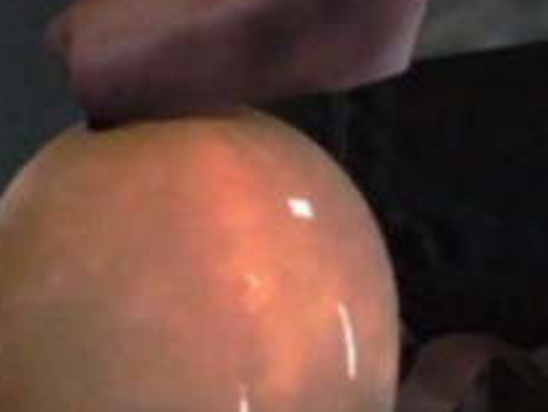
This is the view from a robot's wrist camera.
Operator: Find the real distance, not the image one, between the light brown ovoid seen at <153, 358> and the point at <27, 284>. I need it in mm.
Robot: Estimated: 13 millimetres.
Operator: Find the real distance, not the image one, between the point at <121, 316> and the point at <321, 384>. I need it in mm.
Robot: Estimated: 18 millimetres.
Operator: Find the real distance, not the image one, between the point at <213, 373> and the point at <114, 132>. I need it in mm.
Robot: Estimated: 24 millimetres.
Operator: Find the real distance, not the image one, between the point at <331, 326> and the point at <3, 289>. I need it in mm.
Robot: Estimated: 28 millimetres.
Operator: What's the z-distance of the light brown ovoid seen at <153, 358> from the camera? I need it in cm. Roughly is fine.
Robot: Close to 10 centimetres.
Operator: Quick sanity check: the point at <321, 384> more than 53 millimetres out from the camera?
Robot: yes
